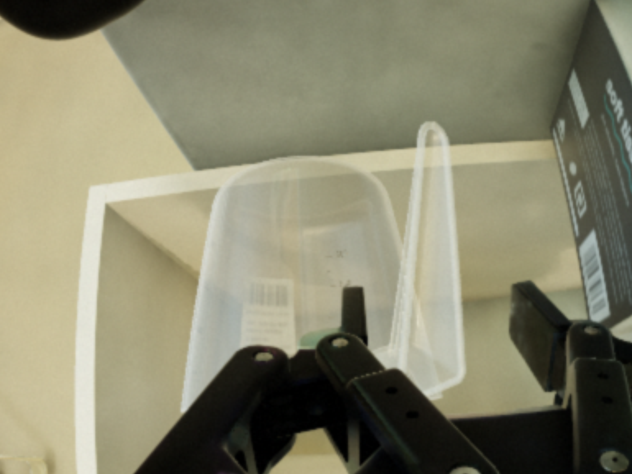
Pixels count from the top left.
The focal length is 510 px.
How far sideways, vertically and forward or back is point [368, 156] from the tool tip (centimeters)?
To get to point [368, 156]: 1.7 cm left, 3.5 cm up and 12.4 cm forward.
Given the gripper's current pointing direction, how far ahead of the fingertips is point [539, 228] (centimeters)?
Point [539, 228] is 21.1 cm ahead.
Is the gripper currently to the right of point [539, 228], so that it must move left? Reply YES or NO.
NO.
Check whether point [110, 237] lies right of the TCP. Reply YES or NO.
NO.
How far forward is point [110, 237], measured from the fingertips along where the gripper points (centimeters)?
About 11.8 cm.
